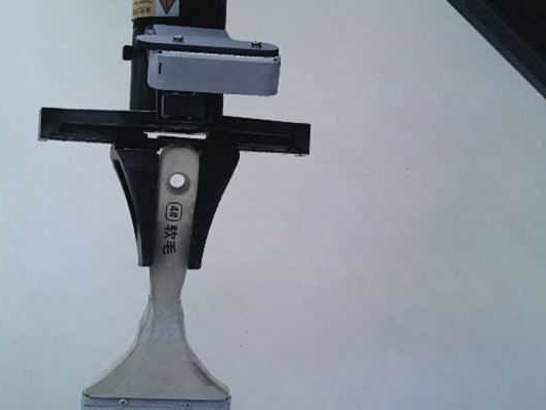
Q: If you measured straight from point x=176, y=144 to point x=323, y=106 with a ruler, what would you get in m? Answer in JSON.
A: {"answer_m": 0.42}
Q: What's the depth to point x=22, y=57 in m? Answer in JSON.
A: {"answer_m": 1.53}
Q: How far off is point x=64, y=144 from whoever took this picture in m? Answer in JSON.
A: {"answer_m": 1.47}
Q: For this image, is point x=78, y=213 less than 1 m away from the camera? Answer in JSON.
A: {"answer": false}
